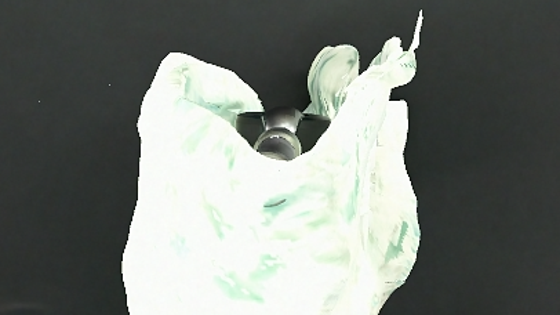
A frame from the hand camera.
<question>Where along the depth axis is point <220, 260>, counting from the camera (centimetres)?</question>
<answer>14.7</answer>
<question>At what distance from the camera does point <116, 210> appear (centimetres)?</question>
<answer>36.0</answer>
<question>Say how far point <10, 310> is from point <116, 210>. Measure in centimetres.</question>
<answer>13.0</answer>
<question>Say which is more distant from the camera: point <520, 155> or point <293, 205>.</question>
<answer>point <520, 155></answer>
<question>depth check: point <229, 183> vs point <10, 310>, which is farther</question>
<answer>point <10, 310></answer>
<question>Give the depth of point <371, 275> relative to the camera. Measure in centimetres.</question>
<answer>21.0</answer>
